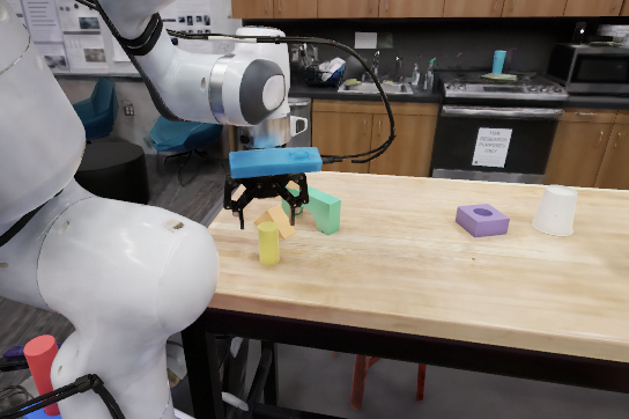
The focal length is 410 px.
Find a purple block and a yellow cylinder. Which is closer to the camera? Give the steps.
Purple block: pixel (474, 220), depth ≈ 85.4 cm
Yellow cylinder: pixel (266, 258), depth ≈ 77.0 cm
Comparison: 77.0 < 85.4
Answer: yellow cylinder
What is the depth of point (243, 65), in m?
0.53
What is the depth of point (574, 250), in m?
0.81
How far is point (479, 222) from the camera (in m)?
0.85
